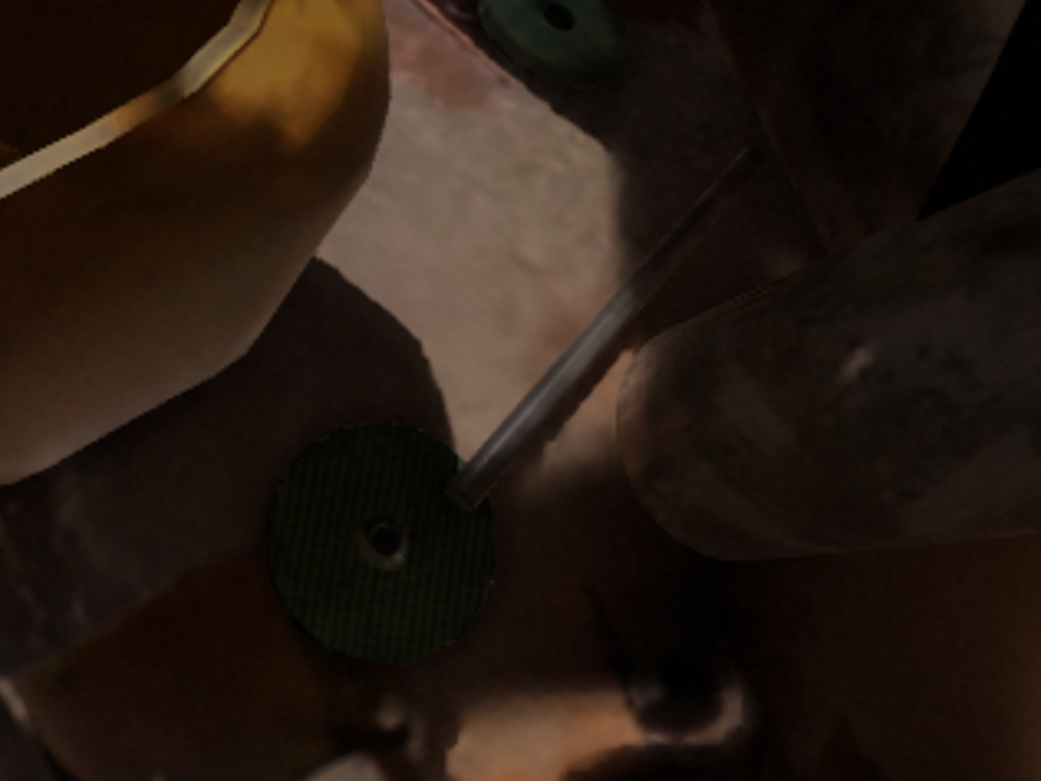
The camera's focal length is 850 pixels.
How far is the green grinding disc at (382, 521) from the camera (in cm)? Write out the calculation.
Actual size ≈ 7.5 cm
Opposite edges: (382, 422), (382, 665)
Size in pixels = 665 - 422 = 243 px
Distance from the camera = focal length * actual size / size in pixels = 850 * 7.5 / 243 = 26.2 cm
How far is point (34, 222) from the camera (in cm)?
8.3
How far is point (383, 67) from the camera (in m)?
0.140
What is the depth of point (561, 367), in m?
0.287
